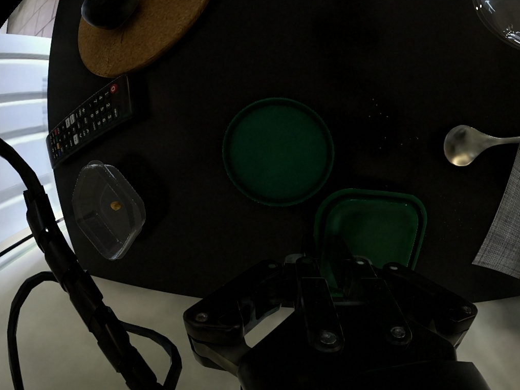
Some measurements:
Which is closer to the end-of-arm tool, the black remote control seen at x=120, y=102 or the silver spoon seen at x=466, y=149?
The silver spoon.
Which is closer to the end-of-arm tool, the clear plastic container seen at x=91, y=220 or the green lid seen at x=299, y=162?
The green lid.
